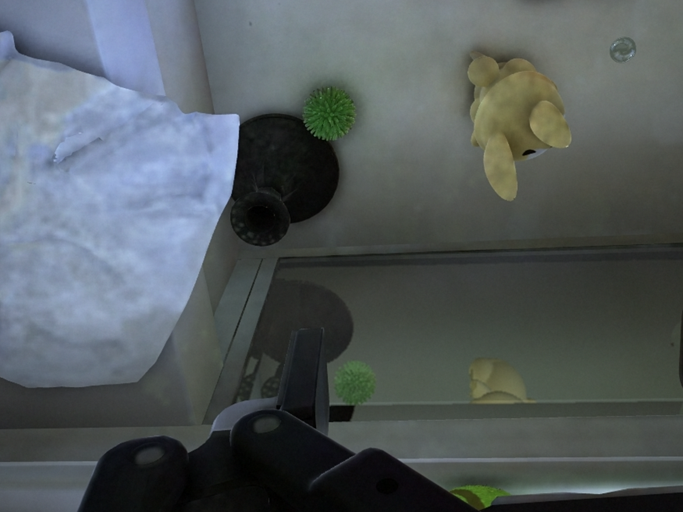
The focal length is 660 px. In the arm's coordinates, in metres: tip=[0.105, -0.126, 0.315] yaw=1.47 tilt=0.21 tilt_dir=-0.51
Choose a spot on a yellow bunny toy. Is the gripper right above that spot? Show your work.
Yellow bunny toy: pixel (529, 107)
Going straight down, the gripper lands at: (433, 44)
Error right in the image: about 0.054 m
Error up in the image: about -0.021 m
Image right, in the arm's axes = (cos(yaw), sin(yaw)) = (cos(1.47), sin(1.47)) = (0.101, 0.995)
Image up, in the arm's axes = (-sin(yaw), cos(yaw)) = (-0.995, 0.101)
Move = error right * image right + error up * image up = 0.054 * (0.101, 0.995) + (-0.021) * (-0.995, 0.101) = (0.026, 0.052) m
New position = tip + move = (0.105, -0.126) + (0.026, 0.052) = (0.131, -0.074) m
Length of the move = sqrt(0.026^2 + 0.052^2) = 0.058 m
Lined up (within 0.02 m)? 0.058 >= 0.02, so no
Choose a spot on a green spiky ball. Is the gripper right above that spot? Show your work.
Green spiky ball: pixel (328, 121)
Going straight down, the gripper lands at: (433, 44)
Error right in the image: about -0.077 m
Error up in the image: about -0.045 m
Image right, in the arm's axes = (cos(yaw), sin(yaw)) = (cos(1.47), sin(1.47)) = (0.101, 0.995)
Image up, in the arm's axes = (-sin(yaw), cos(yaw)) = (-0.995, 0.101)
Move = error right * image right + error up * image up = -0.077 * (0.101, 0.995) + (-0.045) * (-0.995, 0.101) = (0.037, -0.081) m
New position = tip + move = (0.105, -0.126) + (0.037, -0.081) = (0.142, -0.207) m
Length of the move = sqrt(0.037^2 + (-0.081)^2) = 0.089 m
Lined up (within 0.02 m)? 0.089 >= 0.02, so no
